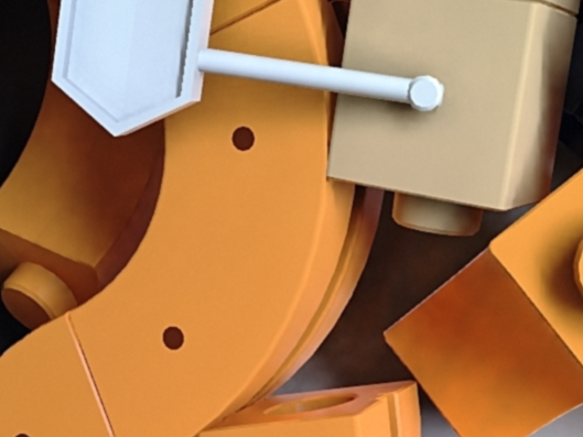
Prompt: What is the distance between the camera and the surface at (x=236, y=393)? Give it in cm. Answer in a sentence.
Response: The camera is separated from the surface at (x=236, y=393) by 21.9 cm.

Prompt: Who is nearer to the camera, the surface at (x=235, y=319) or the surface at (x=36, y=127)? Answer in a sentence.
Response: Comparing the surface at (x=235, y=319) and the surface at (x=36, y=127), the smaller distance from the camera belongs to the surface at (x=235, y=319).

Prompt: which of the surface at (x=460, y=263) and the surface at (x=346, y=271) does the camera see from farther away
Answer in a sentence.
Response: Of the two, the surface at (x=460, y=263) and the surface at (x=346, y=271), the farther is the surface at (x=460, y=263).

Prompt: How far is the surface at (x=72, y=263) from where the picture was taken? Give it in cm. Use a full sentence.
Response: The distance from the camera to the surface at (x=72, y=263) comes out to 25.8 cm.

Prompt: distance between the surface at (x=236, y=393) and the surface at (x=46, y=211)? Give it in cm. Answer in a sentence.
Response: The surface at (x=236, y=393) and the surface at (x=46, y=211) are 7.2 cm apart.

Prompt: distance from camera to the surface at (x=46, y=211)? Give it in cm. Answer in a sentence.
Response: The range from the camera to the surface at (x=46, y=211) is 26.5 cm.

Prompt: Measure the surface at (x=346, y=271) to the surface at (x=36, y=127), straight line. Give it in cm. Answer in a sentence.
Response: Measured in 3D, the distance from the surface at (x=346, y=271) to the surface at (x=36, y=127) is 8.7 cm.

Prompt: What is the distance between the surface at (x=235, y=319) and the surface at (x=460, y=263), measured point to point? Give it in cm. Answer in a sentence.
Response: Measured in 3D, the distance from the surface at (x=235, y=319) to the surface at (x=460, y=263) is 7.0 cm.

